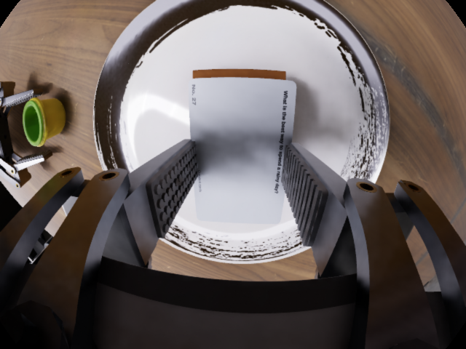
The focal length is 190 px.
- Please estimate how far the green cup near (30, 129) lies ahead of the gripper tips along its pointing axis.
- around 0.018 meters
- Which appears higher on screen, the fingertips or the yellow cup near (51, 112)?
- the yellow cup near (51, 112)
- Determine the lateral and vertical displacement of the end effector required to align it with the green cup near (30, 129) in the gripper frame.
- left by 0.237 meters and up by 0.034 meters
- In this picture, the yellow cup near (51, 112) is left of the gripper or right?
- left
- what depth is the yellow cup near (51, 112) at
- around 0.125 meters
